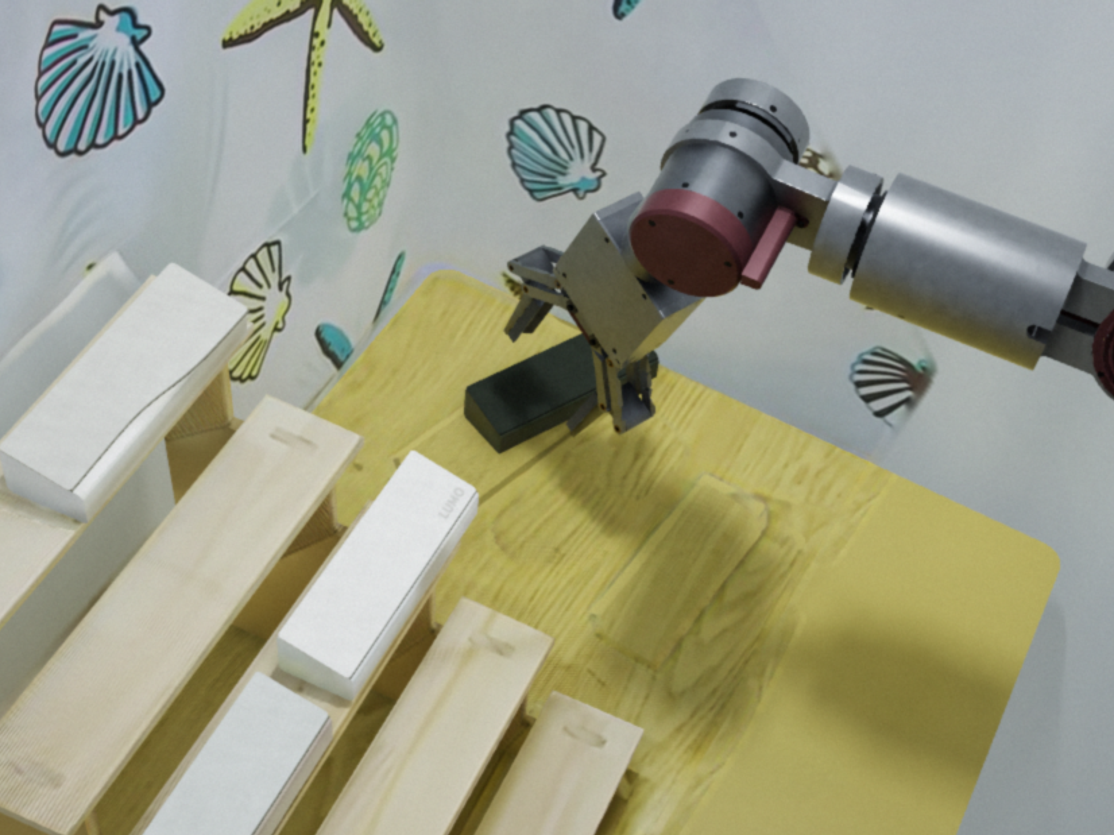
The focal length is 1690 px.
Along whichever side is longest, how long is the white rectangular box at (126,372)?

16.2 centimeters

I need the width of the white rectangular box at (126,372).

5.8 centimeters

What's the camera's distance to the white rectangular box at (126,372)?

90.4 centimeters

